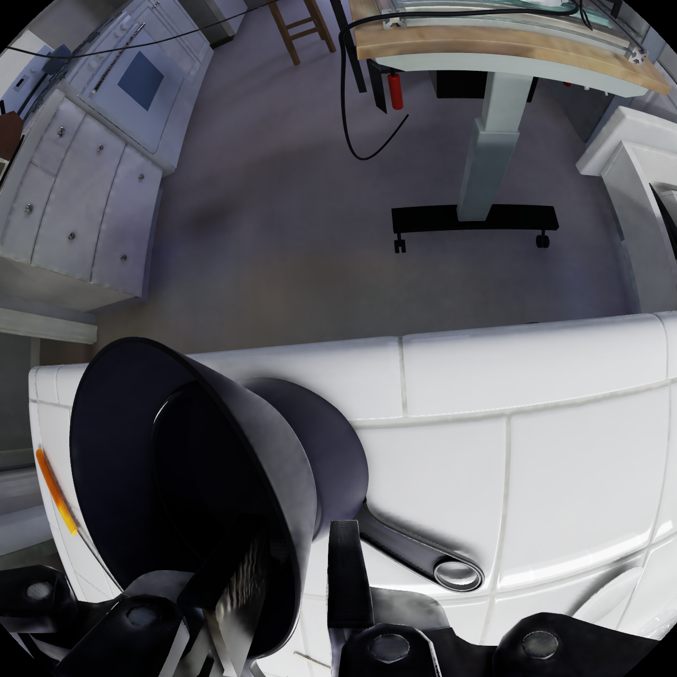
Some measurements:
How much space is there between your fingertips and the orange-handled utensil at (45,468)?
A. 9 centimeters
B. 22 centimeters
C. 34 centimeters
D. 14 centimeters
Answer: C
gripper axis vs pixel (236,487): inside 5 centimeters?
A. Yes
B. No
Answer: A
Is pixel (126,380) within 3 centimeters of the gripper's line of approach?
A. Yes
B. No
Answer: B
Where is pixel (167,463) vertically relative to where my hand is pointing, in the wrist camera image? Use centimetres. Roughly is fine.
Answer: 1 centimeter up.
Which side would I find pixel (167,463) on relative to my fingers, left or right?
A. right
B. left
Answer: B
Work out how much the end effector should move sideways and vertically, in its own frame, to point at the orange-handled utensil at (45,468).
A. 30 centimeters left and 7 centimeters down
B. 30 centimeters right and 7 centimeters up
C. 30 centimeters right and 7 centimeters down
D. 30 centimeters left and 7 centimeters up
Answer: A
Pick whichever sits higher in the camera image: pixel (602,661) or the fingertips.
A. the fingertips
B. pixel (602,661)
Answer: A
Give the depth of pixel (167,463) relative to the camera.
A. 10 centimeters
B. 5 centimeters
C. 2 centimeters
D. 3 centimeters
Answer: A
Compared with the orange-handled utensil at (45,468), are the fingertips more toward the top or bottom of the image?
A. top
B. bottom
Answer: B
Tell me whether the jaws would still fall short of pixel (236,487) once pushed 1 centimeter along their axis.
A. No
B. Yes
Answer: B
